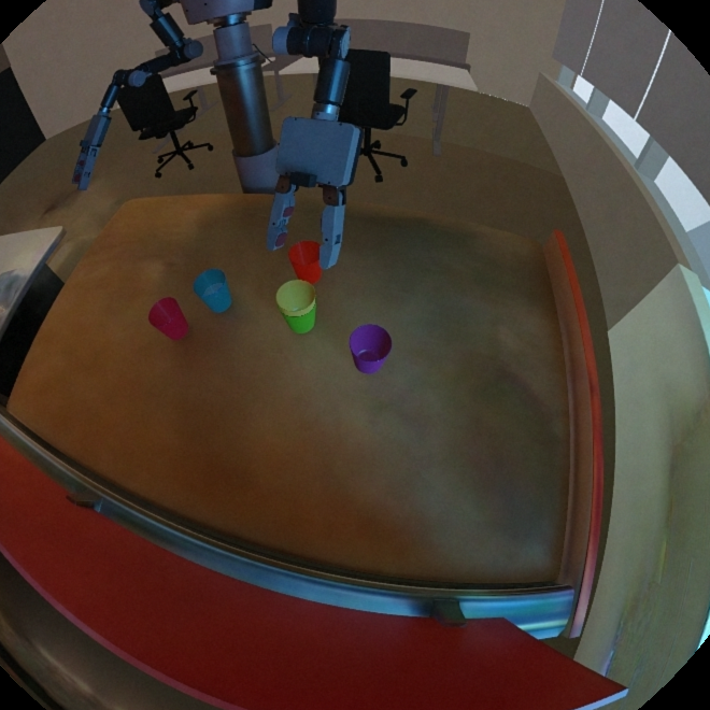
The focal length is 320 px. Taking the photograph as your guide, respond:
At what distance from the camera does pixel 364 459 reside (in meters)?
0.565

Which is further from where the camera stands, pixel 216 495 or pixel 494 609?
pixel 216 495

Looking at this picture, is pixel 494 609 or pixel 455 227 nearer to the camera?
pixel 494 609

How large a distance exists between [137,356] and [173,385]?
0.148 m

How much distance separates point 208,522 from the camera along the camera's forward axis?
1.633 ft

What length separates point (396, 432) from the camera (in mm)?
589

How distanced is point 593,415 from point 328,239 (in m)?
0.644

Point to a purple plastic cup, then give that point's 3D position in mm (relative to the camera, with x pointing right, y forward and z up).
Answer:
[369, 358], at (30, 655, -8)

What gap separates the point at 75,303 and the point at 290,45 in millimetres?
933

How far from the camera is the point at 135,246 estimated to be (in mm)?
818

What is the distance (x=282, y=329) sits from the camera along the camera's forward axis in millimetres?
683

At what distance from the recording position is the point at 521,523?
1.658 feet

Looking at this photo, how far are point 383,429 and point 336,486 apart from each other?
0.457ft

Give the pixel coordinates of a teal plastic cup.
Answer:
(216,300)

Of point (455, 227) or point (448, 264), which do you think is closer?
point (448, 264)

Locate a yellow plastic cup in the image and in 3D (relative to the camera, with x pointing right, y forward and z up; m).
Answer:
(293, 298), at (-0.130, 0.654, 0.119)

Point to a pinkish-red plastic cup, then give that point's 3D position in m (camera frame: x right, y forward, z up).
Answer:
(169,308), at (-0.429, 0.646, 0.109)

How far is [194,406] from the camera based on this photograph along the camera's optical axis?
0.599m

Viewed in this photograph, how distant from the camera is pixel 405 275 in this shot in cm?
75.7

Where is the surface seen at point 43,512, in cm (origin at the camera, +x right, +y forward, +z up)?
(-45.3, 26.2, -23.4)

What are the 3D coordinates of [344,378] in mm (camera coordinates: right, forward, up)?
(-20, 636, -46)
